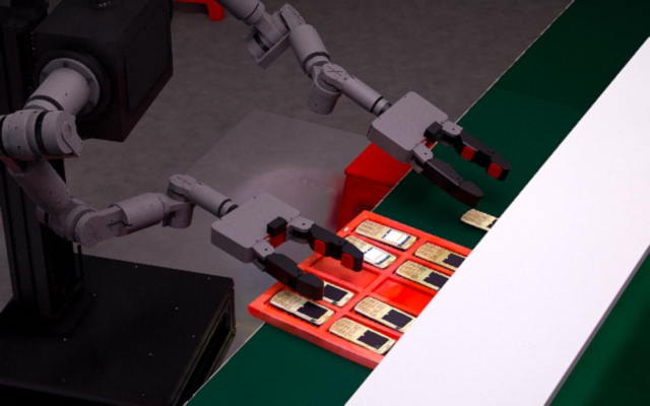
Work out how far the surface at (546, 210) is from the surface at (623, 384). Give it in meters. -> About 0.62 m.
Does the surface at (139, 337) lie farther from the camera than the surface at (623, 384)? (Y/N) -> Y.
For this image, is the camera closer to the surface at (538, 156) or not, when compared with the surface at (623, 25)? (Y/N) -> Y.
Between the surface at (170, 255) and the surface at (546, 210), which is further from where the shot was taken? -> The surface at (170, 255).
